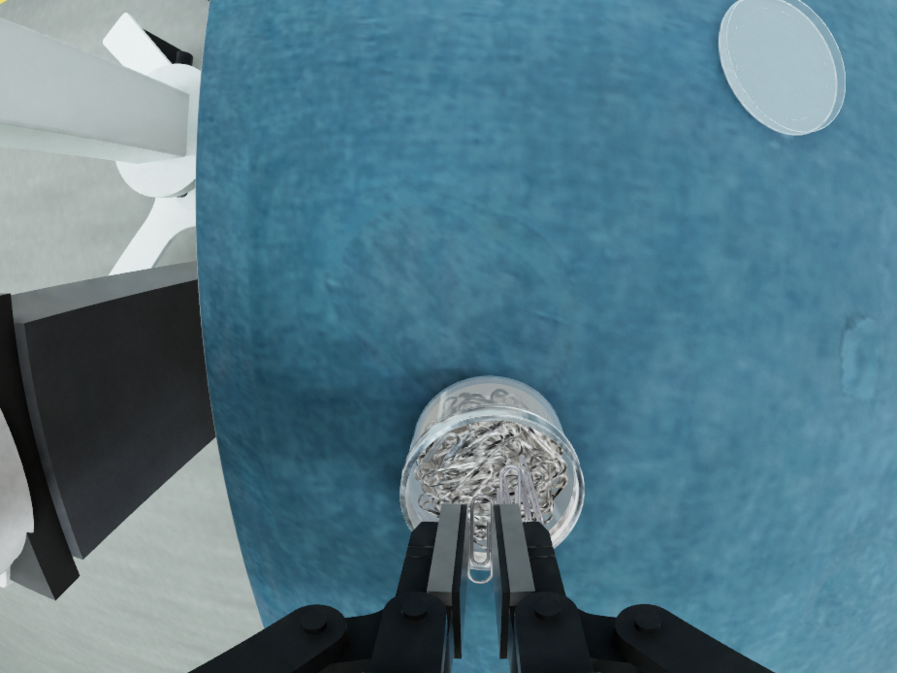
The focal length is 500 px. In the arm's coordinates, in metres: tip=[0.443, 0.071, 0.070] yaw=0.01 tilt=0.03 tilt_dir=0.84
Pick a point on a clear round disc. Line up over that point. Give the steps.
Clear round disc: pixel (799, 64)
Where the gripper would land: (478, 490)
Offset right in the image ≈ 0.134 m
Offset up in the image ≈ 0.155 m
Image right, in the arm's axes = (cos(yaw), sin(yaw)) = (cos(0.01), sin(0.01)) = (1.000, 0.010)
Image up, in the arm's axes = (-sin(yaw), cos(yaw)) = (-0.010, 1.000)
Move = offset right · image right + offset up · image up = 0.134 · (1.000, 0.010) + 0.155 · (-0.010, 1.000) = (0.132, 0.156) m
New position = tip + move = (0.443, 0.071) + (0.132, 0.156) = (0.575, 0.227) m
Distance to move = √(0.132² + 0.156²) = 0.204 m
Lined up before moving (within 0.02 m)? 0.204 ≥ 0.02, so no
